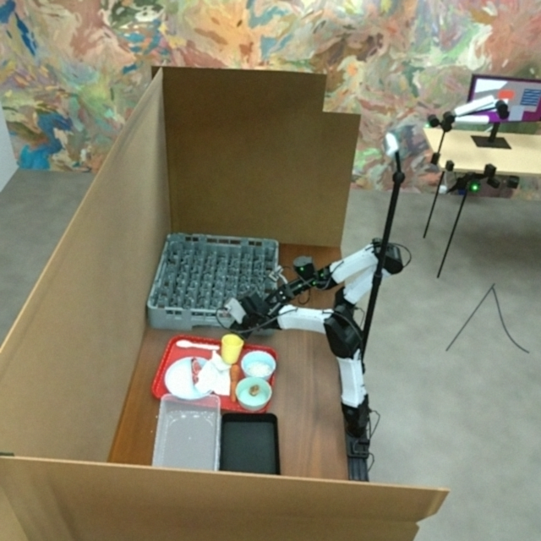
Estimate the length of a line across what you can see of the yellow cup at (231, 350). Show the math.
Actual size ≈ 10.4 cm
Opposite edges: (231, 363), (233, 334)
Size in the image = √((233 − 231)² + (363 − 334)²) = 29 px
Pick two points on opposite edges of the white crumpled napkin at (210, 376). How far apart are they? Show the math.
Actual size ≈ 11.4 cm
Opposite edges: (197, 375), (229, 378)
Size in the image = √((229 − 197)² + (378 − 375)²) = 32 px
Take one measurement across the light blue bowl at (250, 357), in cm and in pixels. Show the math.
Actual size ≈ 12.0 cm
Opposite edges: (241, 362), (274, 368)
Size in the image = √((274 − 241)² + (368 − 362)²) = 34 px
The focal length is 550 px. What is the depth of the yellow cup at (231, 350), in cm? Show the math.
Distance = focal length × actual size / size in the image = 550 × 10.4 / 29 = 197.2 cm
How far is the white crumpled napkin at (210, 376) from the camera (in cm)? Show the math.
Distance = focal length × actual size / size in the image = 550 × 11.4 / 32 = 195.9 cm
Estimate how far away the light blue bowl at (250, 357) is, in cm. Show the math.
Distance = focal length × actual size / size in the image = 550 × 12.0 / 34 = 194.1 cm
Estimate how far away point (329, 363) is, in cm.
205.5
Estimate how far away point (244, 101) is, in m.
2.191
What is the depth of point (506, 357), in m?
3.185
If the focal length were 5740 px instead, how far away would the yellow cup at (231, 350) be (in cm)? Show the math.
Distance = focal length × actual size / size in the image = 5740 × 10.4 / 29 = 2058.5 cm
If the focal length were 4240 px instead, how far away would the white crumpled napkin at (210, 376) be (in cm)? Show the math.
Distance = focal length × actual size / size in the image = 4240 × 11.4 / 32 = 1510.5 cm
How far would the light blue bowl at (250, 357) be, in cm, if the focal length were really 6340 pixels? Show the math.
Distance = focal length × actual size / size in the image = 6340 × 12.0 / 34 = 2237.6 cm
